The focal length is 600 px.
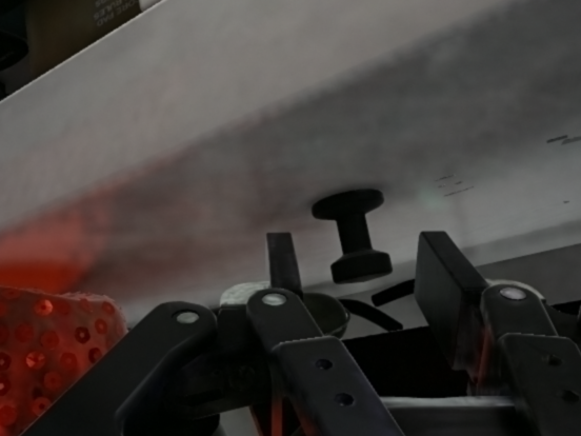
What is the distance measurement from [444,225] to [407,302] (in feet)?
1.233

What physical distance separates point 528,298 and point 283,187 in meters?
0.058

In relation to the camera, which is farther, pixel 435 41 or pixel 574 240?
pixel 574 240

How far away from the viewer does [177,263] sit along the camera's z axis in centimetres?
22.0

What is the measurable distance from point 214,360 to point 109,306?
7.2 centimetres

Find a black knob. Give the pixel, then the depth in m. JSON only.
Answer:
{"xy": [346, 206], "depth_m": 0.156}

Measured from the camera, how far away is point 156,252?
0.190 meters

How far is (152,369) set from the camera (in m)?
0.101

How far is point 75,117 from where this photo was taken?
0.393 feet

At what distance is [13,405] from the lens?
14.4cm

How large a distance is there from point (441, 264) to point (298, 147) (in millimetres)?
56

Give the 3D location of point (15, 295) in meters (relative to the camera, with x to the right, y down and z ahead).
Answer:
(-0.074, 0.021, 0.158)

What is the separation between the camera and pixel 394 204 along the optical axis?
0.617 ft

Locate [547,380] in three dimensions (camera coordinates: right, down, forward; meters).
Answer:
(0.040, 0.025, 0.095)

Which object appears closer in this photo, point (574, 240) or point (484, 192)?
point (484, 192)

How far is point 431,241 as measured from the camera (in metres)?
0.162

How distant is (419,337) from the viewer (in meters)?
0.345

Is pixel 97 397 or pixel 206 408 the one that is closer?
pixel 97 397
